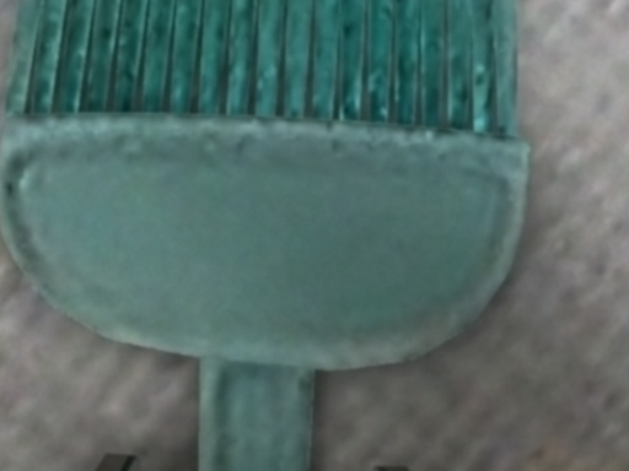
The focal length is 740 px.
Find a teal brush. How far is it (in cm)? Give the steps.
Position in the image: (157, 223)
Opposite edges: (17, 262), (499, 285)
Apparent span = √((499 - 17)² + (285 - 262)²) = 483 px
Physical span ≈ 10.7 cm
Depth = focal length × physical span / apparent span = 740 × 10.7 / 483 = 16.4 cm
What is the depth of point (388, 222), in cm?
15.8
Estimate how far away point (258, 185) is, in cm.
15.7
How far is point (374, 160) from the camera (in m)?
0.16
